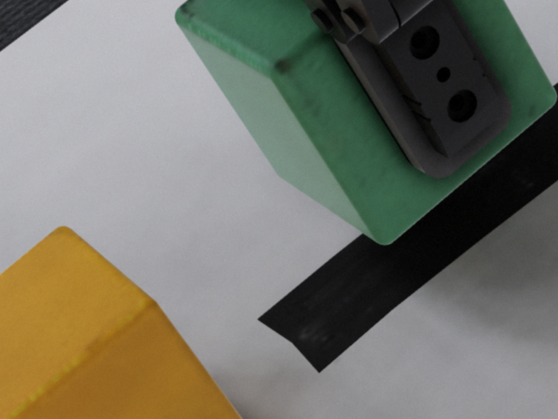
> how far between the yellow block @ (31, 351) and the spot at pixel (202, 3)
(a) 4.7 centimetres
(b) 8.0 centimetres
b
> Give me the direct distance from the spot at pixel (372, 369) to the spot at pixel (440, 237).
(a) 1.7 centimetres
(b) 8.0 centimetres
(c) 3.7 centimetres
c
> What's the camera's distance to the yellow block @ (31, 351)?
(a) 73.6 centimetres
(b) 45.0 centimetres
b
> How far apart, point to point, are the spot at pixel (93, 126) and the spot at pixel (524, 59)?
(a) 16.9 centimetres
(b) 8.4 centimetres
a
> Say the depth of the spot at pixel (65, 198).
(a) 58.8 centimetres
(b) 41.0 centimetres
a
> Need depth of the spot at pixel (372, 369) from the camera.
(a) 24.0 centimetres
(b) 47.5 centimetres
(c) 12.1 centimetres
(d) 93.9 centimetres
b
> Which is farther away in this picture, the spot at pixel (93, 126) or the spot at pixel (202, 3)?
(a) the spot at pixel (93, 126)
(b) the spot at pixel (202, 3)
a
